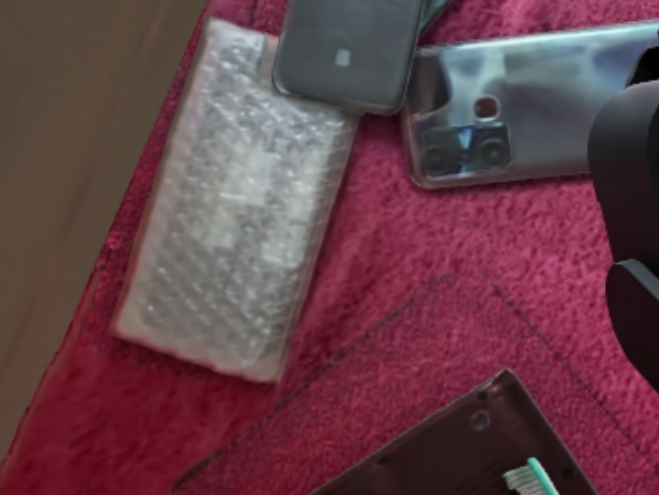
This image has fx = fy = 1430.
### Please report the distance between the lens and the bubble wrapped package at (238, 311). Answer in cm.
approximately 72.6 centimetres

### From where this photo was taken, how far away is pixel (584, 367) (cm)?
approximately 71.9 centimetres

### Looking at this photo, what's the depth of pixel (399, 442) (cm)?
approximately 69.1 centimetres

